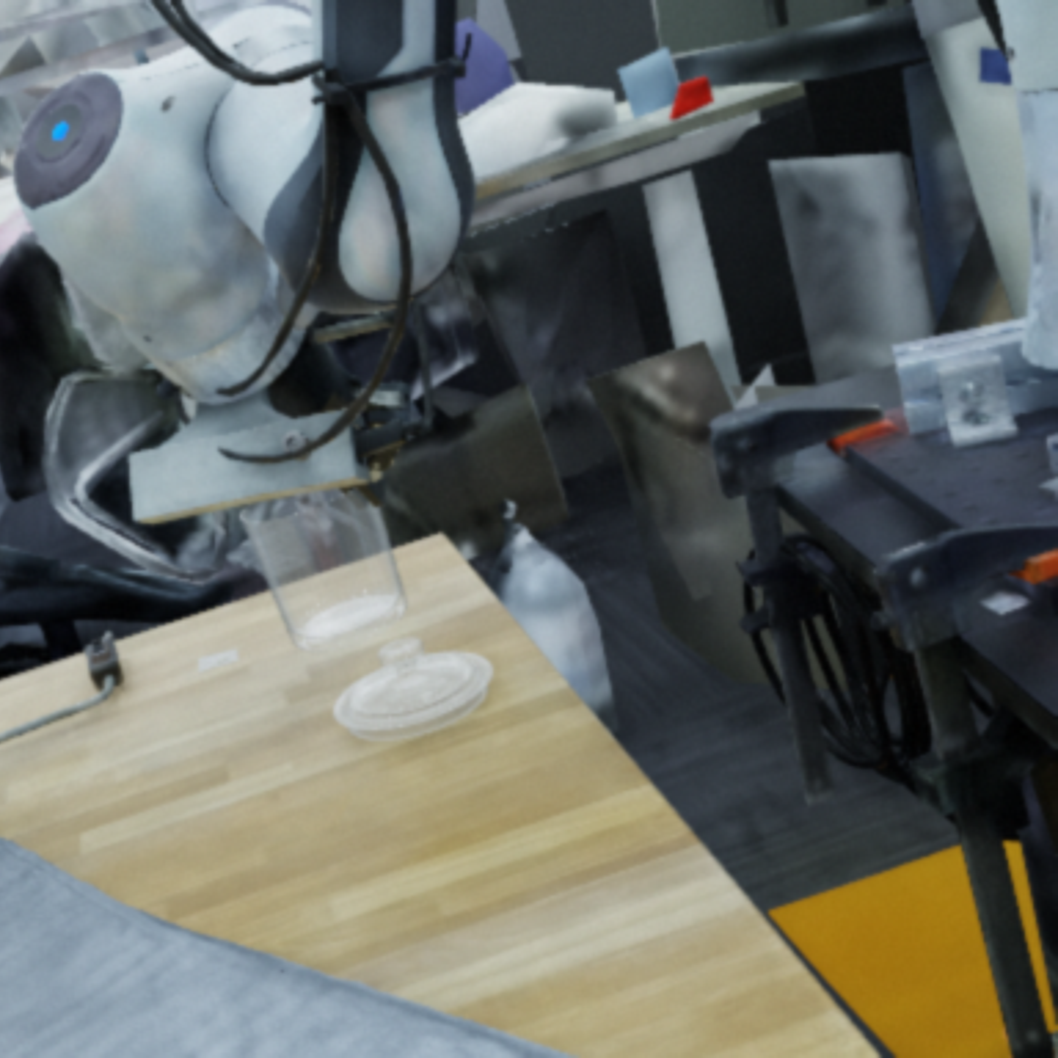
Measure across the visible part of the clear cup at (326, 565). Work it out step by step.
Actual span ≈ 8.3 cm
Edges: (267, 585), (390, 544)
Apparent span = √((390 - 267)² + (585 - 544)²) = 130 px
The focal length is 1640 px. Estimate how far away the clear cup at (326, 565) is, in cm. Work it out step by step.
Depth = focal length × actual span / apparent span = 1640 × 8.3 / 130 = 104.7 cm
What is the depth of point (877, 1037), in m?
1.684
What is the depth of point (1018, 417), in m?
0.937
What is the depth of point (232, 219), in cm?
82.0
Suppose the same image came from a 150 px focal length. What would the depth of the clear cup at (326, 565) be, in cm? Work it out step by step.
Depth = focal length × actual span / apparent span = 150 × 8.3 / 130 = 9.6 cm
